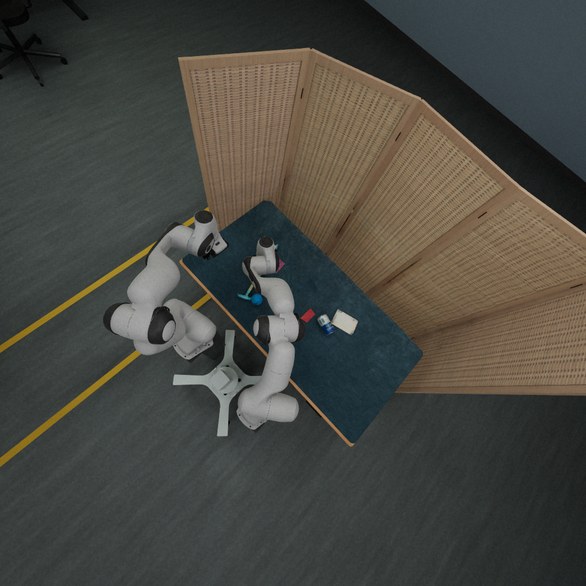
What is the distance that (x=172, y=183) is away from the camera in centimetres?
260.3

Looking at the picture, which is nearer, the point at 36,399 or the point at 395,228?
the point at 395,228

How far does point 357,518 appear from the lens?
201.8 cm

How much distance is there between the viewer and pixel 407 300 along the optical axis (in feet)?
6.424

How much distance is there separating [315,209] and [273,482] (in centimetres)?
198.5

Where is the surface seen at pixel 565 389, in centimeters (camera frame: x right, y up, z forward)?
(91.6, -32.6, 92.0)

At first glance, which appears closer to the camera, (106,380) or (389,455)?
(106,380)

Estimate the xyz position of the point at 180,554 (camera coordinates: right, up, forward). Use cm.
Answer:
(-73.7, -171.2, 179.4)

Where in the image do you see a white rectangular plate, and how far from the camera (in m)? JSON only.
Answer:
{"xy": [349, 323], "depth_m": 1.673}

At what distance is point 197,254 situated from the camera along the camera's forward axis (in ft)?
3.580

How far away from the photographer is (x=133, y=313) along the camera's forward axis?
83.8cm

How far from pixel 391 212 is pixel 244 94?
930 millimetres

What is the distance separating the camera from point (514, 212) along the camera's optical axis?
1.080 m

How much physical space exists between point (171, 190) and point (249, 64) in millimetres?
1848

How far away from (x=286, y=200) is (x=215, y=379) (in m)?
1.252

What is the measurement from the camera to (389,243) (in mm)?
1695

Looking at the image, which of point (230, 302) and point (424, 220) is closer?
point (424, 220)

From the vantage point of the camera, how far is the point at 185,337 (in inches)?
55.05
